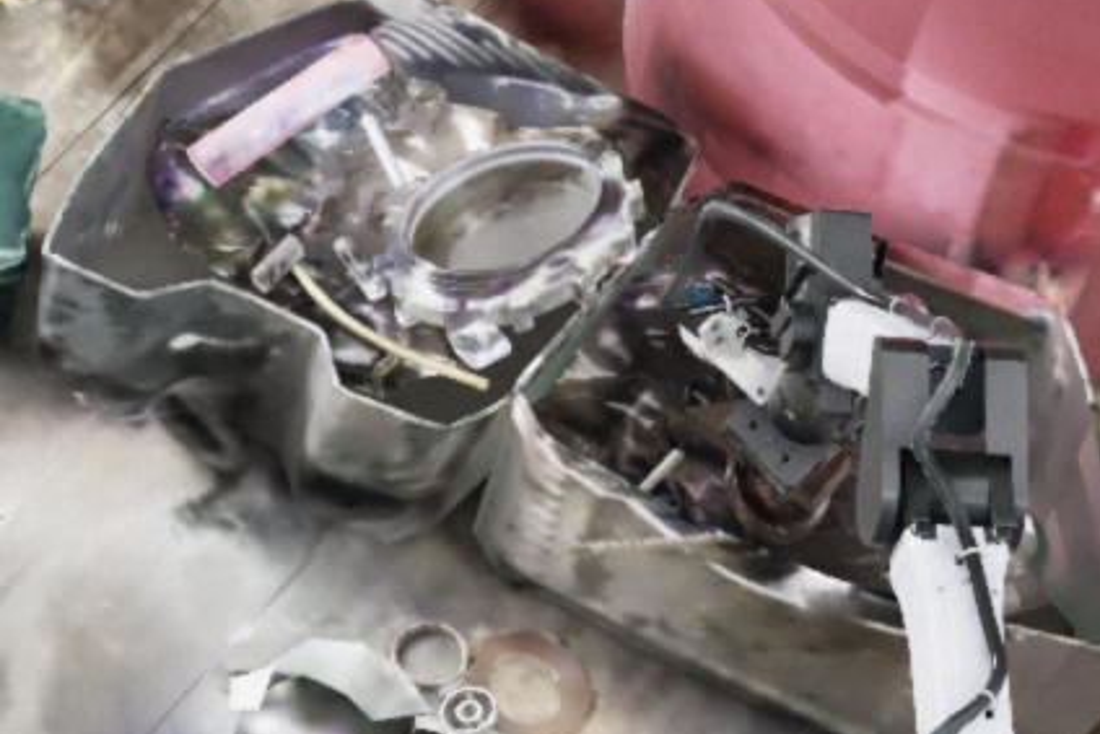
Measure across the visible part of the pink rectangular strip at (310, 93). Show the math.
Physical size ≈ 15.4 cm
Edge pixels: (200, 168), (378, 49)
Apparent size = sqrt((378 - 200)^2 + (168 - 49)^2) = 214 px
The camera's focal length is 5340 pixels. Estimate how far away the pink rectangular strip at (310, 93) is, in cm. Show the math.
Depth = focal length * physical size / apparent size = 5340 * 15.4 / 214 = 384.3 cm
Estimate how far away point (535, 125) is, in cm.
385.0
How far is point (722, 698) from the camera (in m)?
3.792
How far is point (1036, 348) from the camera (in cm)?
372.0
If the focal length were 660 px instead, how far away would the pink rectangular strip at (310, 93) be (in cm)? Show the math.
Depth = focal length * physical size / apparent size = 660 * 15.4 / 214 = 47.5 cm
